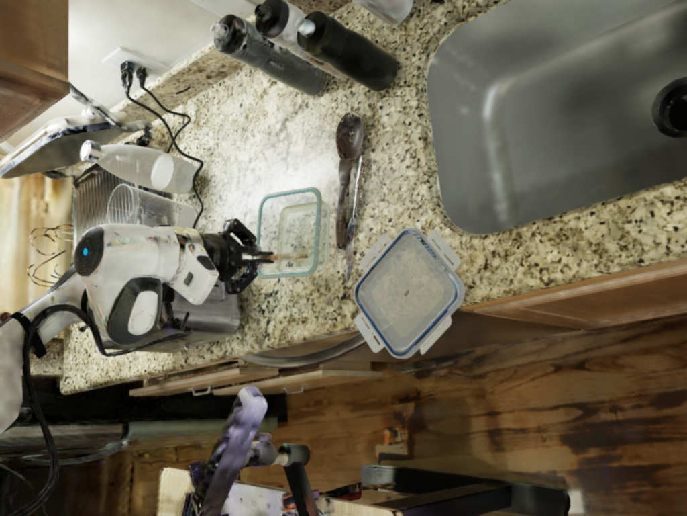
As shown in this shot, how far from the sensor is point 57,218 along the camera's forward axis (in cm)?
187.2

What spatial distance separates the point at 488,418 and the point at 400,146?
1.096 metres

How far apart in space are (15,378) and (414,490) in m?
1.389

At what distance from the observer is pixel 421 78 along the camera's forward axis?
118.0 centimetres

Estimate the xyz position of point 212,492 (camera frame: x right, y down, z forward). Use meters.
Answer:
(-0.158, 0.282, 0.806)

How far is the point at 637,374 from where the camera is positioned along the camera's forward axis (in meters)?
1.730

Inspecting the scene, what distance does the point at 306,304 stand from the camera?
4.165ft

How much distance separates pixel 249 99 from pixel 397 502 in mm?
950

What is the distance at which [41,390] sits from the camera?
180.1 centimetres

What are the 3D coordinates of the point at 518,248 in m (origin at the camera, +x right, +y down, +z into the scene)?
(0.264, -0.015, 1.006)

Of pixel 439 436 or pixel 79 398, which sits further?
pixel 439 436

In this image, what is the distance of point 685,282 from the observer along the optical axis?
3.998 feet

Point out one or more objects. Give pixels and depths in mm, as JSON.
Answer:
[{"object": "power cord", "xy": [127, 93], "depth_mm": 1442}, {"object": "container lid", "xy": [378, 310], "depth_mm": 1154}, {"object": "dark brown utensil", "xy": [351, 134], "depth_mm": 1250}]

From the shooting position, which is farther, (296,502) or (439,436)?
(439,436)

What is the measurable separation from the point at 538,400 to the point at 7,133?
148.9 centimetres

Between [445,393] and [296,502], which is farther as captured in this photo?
[445,393]

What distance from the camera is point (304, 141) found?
1.336m

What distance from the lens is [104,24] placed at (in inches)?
52.78
